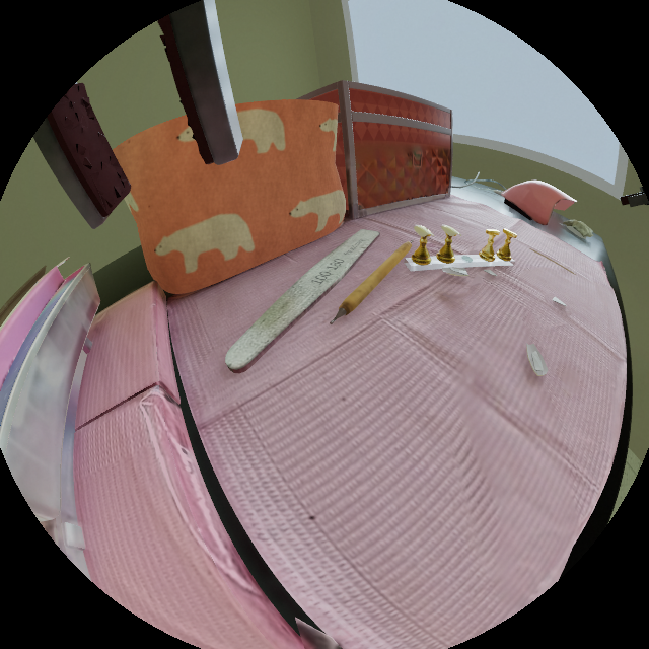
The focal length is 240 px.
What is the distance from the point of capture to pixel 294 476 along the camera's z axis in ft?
0.233

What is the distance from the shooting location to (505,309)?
0.398ft

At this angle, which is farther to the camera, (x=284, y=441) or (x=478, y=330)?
(x=478, y=330)

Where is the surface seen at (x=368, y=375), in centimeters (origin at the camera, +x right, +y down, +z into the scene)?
(1.9, 2.2, 10.0)

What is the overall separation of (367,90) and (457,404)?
291 mm

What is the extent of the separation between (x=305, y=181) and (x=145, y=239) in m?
0.134

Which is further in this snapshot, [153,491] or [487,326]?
[487,326]

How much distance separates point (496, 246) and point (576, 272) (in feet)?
0.361

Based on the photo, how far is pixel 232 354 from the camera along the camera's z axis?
112mm

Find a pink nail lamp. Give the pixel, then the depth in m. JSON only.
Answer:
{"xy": [533, 194], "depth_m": 0.250}

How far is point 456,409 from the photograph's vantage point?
8.2 centimetres

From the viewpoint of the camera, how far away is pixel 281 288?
0.157 m

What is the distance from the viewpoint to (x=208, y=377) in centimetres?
10.6

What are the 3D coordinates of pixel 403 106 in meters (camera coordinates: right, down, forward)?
(0.095, -0.264, 0.194)

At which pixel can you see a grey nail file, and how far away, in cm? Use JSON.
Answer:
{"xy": [307, 298], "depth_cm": 13.9}

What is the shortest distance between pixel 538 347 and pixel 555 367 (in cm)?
1.6

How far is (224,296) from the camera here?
158mm

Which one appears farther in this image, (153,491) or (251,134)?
(251,134)

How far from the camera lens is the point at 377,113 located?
18.6cm
